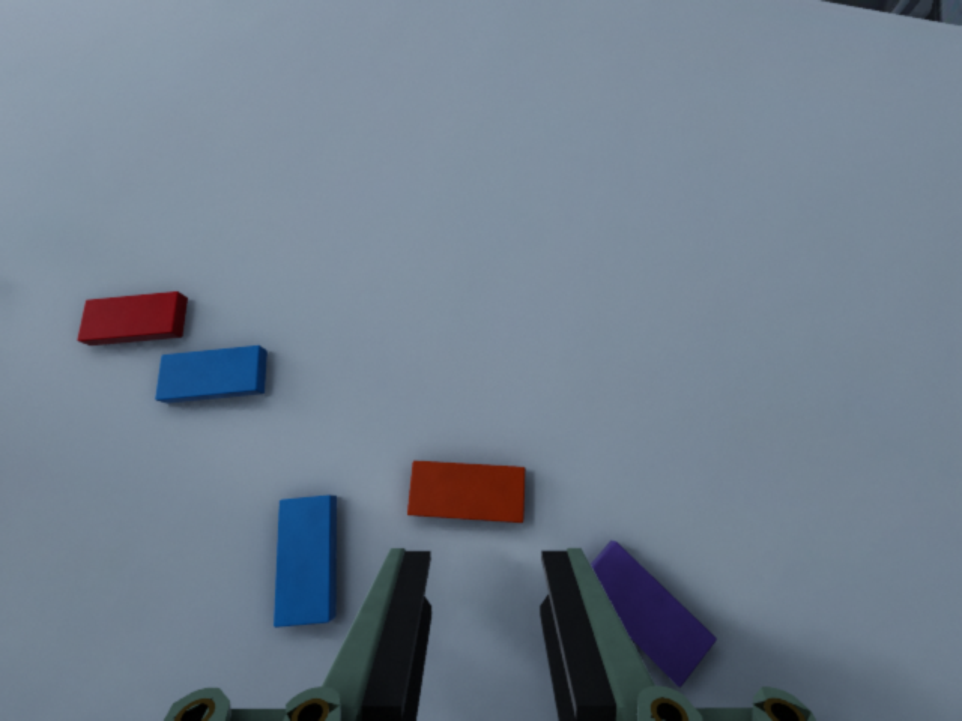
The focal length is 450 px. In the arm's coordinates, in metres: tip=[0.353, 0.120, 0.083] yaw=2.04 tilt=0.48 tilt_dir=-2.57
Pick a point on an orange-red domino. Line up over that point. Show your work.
Orange-red domino: pixel (441, 484)
Where the gripper would land: (490, 566)
Error right in the picture ≈ -0.019 m
Error up in the picture ≈ 0.030 m
Picture right, in the arm's axes = (cos(yaw), sin(yaw)) = (cos(2.04), sin(2.04)) = (-0.452, 0.892)
Picture up, in the arm's axes = (-sin(yaw), cos(yaw)) = (-0.892, -0.452)
Move = error right * picture right + error up * picture up = -0.019 * (-0.452, 0.892) + 0.030 * (-0.892, -0.452) = (-0.018, -0.031) m
Target = tip + move = (0.353, 0.120) + (-0.018, -0.031) = (0.335, 0.089) m
Distance to move = sqrt((-0.018)^2 + (-0.031)^2) = 0.036 m
Already lined up (within 0.02 m)? 0.036 >= 0.02, so no
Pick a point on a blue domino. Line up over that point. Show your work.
Blue domino: pixel (316, 547)
Where the gripper would land: (490, 566)
Error right in the picture ≈ -0.066 m
Error up in the picture ≈ 0.008 m
Picture right, in the arm's axes = (cos(yaw), sin(yaw)) = (cos(2.04), sin(2.04)) = (-0.452, 0.892)
Picture up, in the arm's axes = (-sin(yaw), cos(yaw)) = (-0.892, -0.452)
Move = error right * picture right + error up * picture up = -0.066 * (-0.452, 0.892) + 0.008 * (-0.892, -0.452) = (0.023, -0.062) m
Target = tip + move = (0.353, 0.120) + (0.023, -0.062) = (0.376, 0.058) m
Distance to move = sqrt(0.023^2 + (-0.062)^2) = 0.066 m
Already lined up (within 0.02 m)? 0.066 >= 0.02, so no
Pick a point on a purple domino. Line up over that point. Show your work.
Purple domino: pixel (666, 630)
Where the gripper would land: (490, 566)
Error right in the picture ≈ 0.060 m
Error up in the picture ≈ -0.019 m
Picture right, in the arm's axes = (cos(yaw), sin(yaw)) = (cos(2.04), sin(2.04)) = (-0.452, 0.892)
Picture up, in the arm's axes = (-sin(yaw), cos(yaw)) = (-0.892, -0.452)
Move = error right * picture right + error up * picture up = 0.060 * (-0.452, 0.892) + (-0.019) * (-0.892, -0.452) = (-0.010, 0.062) m
Target = tip + move = (0.353, 0.120) + (-0.010, 0.062) = (0.343, 0.182) m
Distance to move = sqrt((-0.010)^2 + 0.062^2) = 0.063 m
Already lined up (within 0.02 m)? 0.063 >= 0.02, so no
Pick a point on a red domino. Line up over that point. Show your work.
Red domino: pixel (155, 310)
Where the gripper would land: (490, 566)
Error right in the picture ≈ -0.150 m
Error up in the picture ≈ 0.106 m
Picture right, in the arm's axes = (cos(yaw), sin(yaw)) = (cos(2.04), sin(2.04)) = (-0.452, 0.892)
Picture up, in the arm's axes = (-sin(yaw), cos(yaw)) = (-0.892, -0.452)
Move = error right * picture right + error up * picture up = -0.150 * (-0.452, 0.892) + 0.106 * (-0.892, -0.452) = (-0.027, -0.182) m
Target = tip + move = (0.353, 0.120) + (-0.027, -0.182) = (0.326, -0.062) m
Distance to move = sqrt((-0.027)^2 + (-0.182)^2) = 0.184 m
Already lined up (within 0.02 m)? 0.184 >= 0.02, so no
